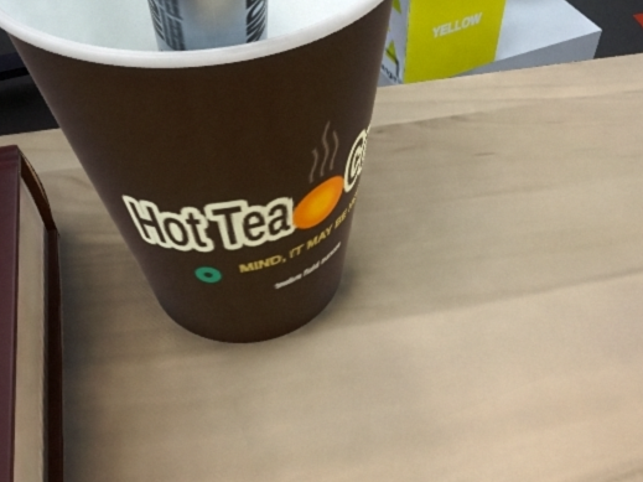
What's the z-distance of the spot at (452,333) from the camera? No need to be exact. Say it as you would aloud. Eight inches.
Of the spot at (139,53) and the spot at (74,476), which has the smaller depth? The spot at (139,53).
Hey, which is nearer the camera, the spot at (143,140) or the spot at (361,394)? The spot at (143,140).
How far are the spot at (452,333) and the spot at (143,140) from each other? No need to be exact. Say it as you would aloud. Four inches.
What distance separates the spot at (155,153) from the spot at (74,476)? No need to be exact. Say it as you would aloud. Four inches.
Compute the norm of the vector from the spot at (139,53) to the spot at (259,297). No need to be exact. Say it as you would aloud. Three inches.
For the spot at (155,153) and the spot at (259,297), whose distance to the camera is larger? The spot at (259,297).
